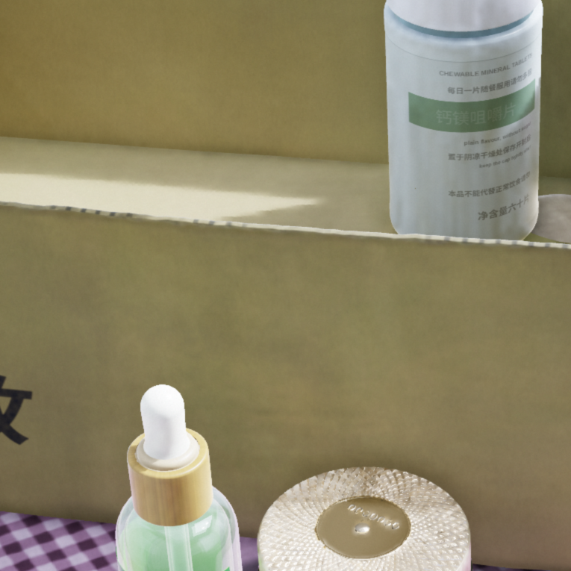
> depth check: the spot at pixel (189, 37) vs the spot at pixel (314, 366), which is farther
spot at pixel (189, 37)
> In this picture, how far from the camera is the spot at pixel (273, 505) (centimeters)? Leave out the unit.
51.2
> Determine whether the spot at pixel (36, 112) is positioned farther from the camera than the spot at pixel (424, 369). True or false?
true
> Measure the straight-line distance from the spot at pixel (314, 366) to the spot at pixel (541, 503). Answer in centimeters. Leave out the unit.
7.2
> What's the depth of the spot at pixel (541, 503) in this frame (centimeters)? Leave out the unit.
53.0
